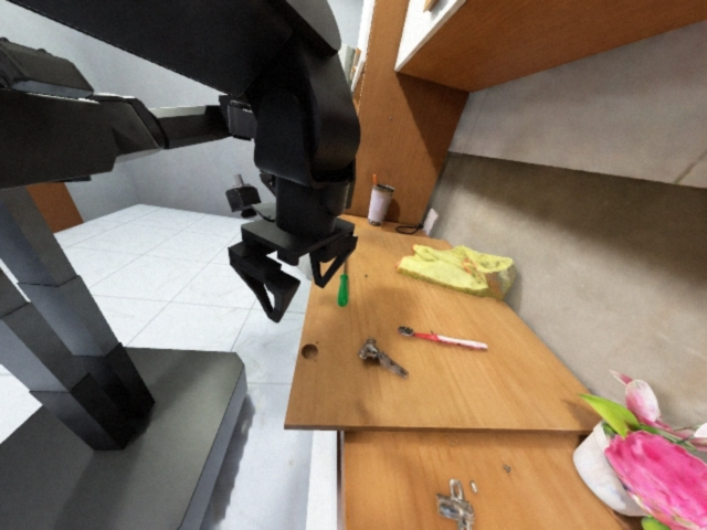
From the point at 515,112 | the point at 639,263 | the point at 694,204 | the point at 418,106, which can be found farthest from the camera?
the point at 418,106

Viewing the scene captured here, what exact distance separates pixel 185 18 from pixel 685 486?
517 millimetres

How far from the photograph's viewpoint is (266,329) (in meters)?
1.468

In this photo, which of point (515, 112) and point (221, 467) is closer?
point (515, 112)

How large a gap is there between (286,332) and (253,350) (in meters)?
0.231

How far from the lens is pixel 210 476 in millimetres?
741

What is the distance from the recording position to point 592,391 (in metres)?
0.374

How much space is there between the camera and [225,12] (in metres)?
0.101

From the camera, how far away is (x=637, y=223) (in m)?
0.345

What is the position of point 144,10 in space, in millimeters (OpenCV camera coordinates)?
(-92, -112, 92)

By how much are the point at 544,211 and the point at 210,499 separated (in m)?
1.441

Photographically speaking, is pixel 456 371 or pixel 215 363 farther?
pixel 215 363

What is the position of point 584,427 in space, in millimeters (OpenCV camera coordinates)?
(347, 244, 314)

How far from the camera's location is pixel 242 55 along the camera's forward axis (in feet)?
0.404

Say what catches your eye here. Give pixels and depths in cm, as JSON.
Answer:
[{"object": "loose silver mounting plate", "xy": [454, 510], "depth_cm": 22.2}, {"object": "metal hinge", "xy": [369, 348], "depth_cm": 36.0}, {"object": "white tumbler", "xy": [384, 192], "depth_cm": 86.7}, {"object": "flower pot", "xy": [630, 455], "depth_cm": 22.5}, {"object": "yellow cloth", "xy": [447, 265], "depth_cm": 58.1}]

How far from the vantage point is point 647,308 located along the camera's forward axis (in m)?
0.324

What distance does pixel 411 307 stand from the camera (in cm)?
47.4

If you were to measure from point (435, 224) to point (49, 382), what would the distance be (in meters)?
1.277
